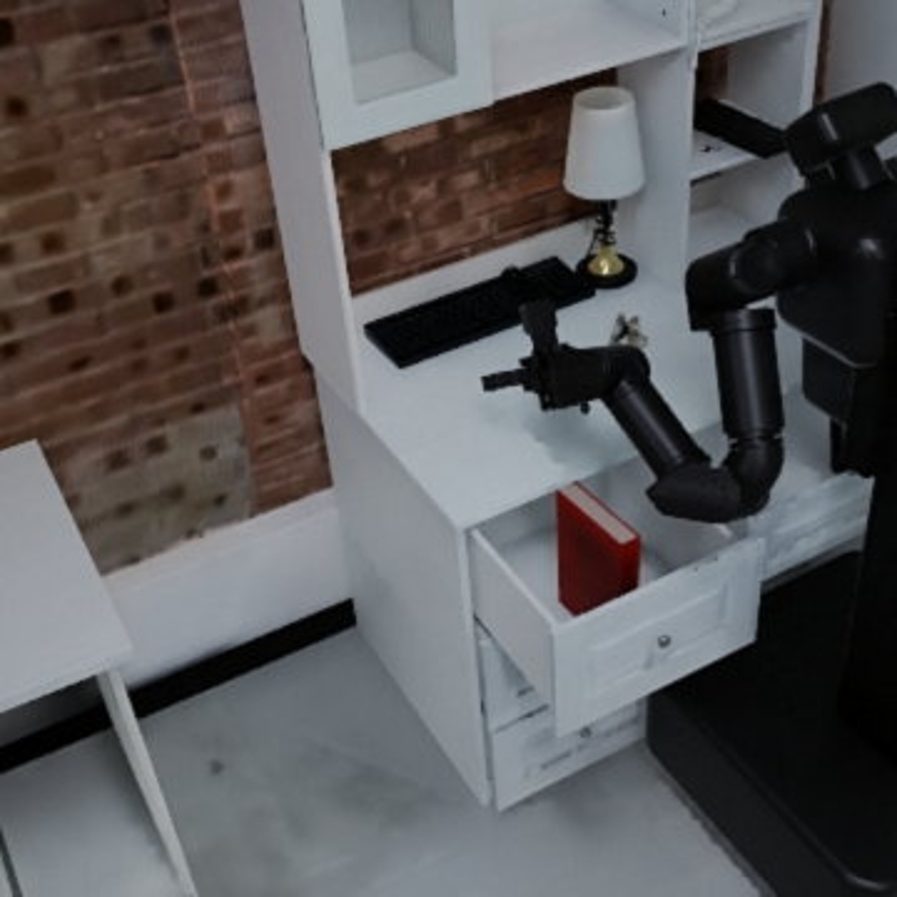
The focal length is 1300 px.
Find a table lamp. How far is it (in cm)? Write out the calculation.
Location: (604, 158)
Edges: (604, 87), (604, 288)
Apparent span = 288 − 87 = 201 px
Actual span ≈ 38.8 cm
Distance = focal length × actual span / apparent span = 1300 × 38.8 / 201 = 250.9 cm
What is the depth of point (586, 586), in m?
2.147
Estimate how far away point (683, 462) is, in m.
1.791
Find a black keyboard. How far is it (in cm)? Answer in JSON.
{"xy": [479, 320], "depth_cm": 251.0}
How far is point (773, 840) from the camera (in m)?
2.189
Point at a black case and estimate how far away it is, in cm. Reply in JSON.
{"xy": [751, 128], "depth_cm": 249.8}
